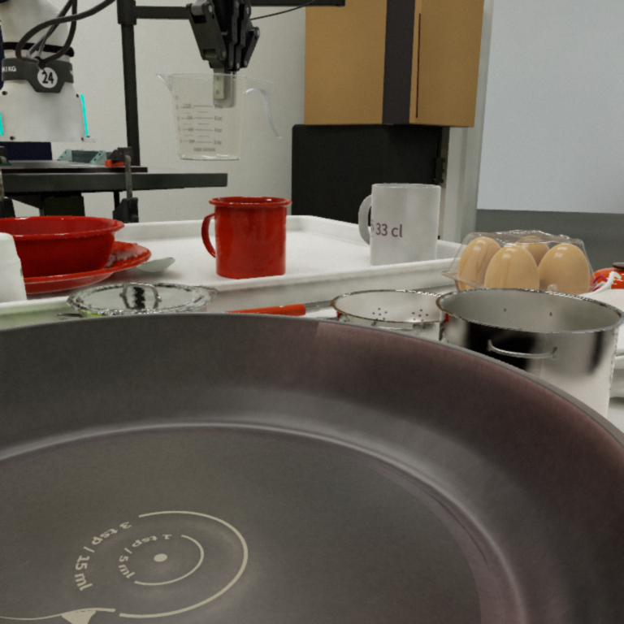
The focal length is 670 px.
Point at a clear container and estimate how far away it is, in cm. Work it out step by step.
Position in the image: (218, 136)
Edge pixels: (218, 73), (218, 160)
Span in the image = 160 - 73 = 87 px
Real span ≈ 8.5 cm
Depth = focal length · real span / span in the image = 670 · 8.5 / 87 = 65.5 cm
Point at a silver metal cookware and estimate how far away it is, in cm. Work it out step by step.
Position in the image: (176, 295)
Edge pixels: (66, 301), (210, 294)
Span in the image = √((210 - 66)² + (301 - 294)²) = 144 px
Real span ≈ 9.8 cm
Depth = focal length · real span / span in the image = 670 · 9.8 / 144 = 45.6 cm
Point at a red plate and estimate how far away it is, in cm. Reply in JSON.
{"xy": [120, 256], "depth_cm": 74.8}
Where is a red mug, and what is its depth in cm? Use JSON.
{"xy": [250, 240], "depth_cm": 69.9}
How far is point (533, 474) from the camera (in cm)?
25.6
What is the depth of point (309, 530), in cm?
25.4
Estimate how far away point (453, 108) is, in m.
2.449
